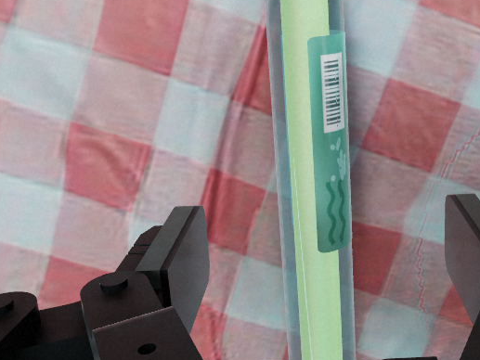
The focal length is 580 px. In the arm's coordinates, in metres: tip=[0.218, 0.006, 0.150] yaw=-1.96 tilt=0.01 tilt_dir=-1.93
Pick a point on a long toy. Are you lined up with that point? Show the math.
Long toy: at (305, 199)
Going straight down, the gripper lands at: (321, 164)
Gap right in the picture ≈ -0.007 m
Gap up in the picture ≈ -0.014 m
Picture right, in the arm's axes = (cos(yaw), sin(yaw)) = (cos(-1.96), sin(-1.96)) = (-0.379, -0.925)
Picture up, in the arm's axes = (-sin(yaw), cos(yaw)) = (0.925, -0.379)
Move = gap right · picture right + gap up · picture up = -0.007 · (-0.379, -0.925) + (-0.014) · (0.925, -0.379) = (-0.010, 0.012) m
Target = tip + move = (0.218, 0.006) + (-0.010, 0.012) = (0.208, 0.018) m
Distance to move = √((-0.010)² + 0.012²) = 0.016 m
Lined up (within 0.02 m)? 0.016 < 0.02, so yes
